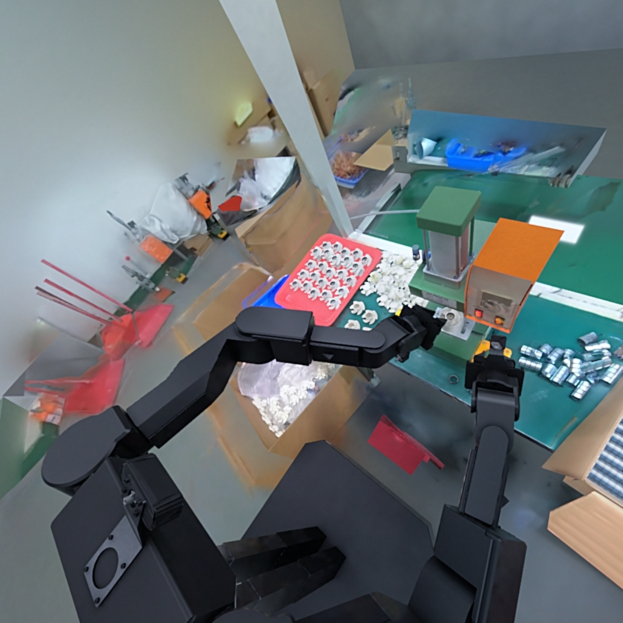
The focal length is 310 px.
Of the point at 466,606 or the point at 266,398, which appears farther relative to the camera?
the point at 266,398

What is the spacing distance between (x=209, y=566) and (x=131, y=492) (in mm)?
146

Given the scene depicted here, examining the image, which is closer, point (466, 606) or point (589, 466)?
point (466, 606)

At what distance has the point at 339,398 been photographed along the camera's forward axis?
1428mm

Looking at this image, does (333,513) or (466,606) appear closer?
(466,606)

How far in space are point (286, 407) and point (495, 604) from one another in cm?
112.8

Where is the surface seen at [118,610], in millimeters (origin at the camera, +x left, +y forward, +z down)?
(220, 352, 340)

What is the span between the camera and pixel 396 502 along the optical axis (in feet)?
3.741

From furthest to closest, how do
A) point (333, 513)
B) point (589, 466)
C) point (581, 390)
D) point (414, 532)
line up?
point (333, 513)
point (414, 532)
point (581, 390)
point (589, 466)

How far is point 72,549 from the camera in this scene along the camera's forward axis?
0.412 m

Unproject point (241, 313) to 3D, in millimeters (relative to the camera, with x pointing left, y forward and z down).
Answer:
(153, 681, 5)

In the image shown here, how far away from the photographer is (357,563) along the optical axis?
1.094 meters

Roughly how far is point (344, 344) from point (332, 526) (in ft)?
3.050

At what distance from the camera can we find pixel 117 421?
532mm

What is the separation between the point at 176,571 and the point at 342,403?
45.66 inches

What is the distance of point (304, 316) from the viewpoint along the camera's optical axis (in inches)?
25.88

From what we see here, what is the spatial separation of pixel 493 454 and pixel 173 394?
22.28 inches

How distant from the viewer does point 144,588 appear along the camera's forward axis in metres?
0.354

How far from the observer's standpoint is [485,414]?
545mm

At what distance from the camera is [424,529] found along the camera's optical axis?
107.2 centimetres

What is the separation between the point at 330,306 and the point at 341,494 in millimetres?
756

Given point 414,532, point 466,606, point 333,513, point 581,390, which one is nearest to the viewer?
point 466,606

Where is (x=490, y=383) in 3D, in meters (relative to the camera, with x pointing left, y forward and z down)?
(-0.338, 0.586, 0.136)
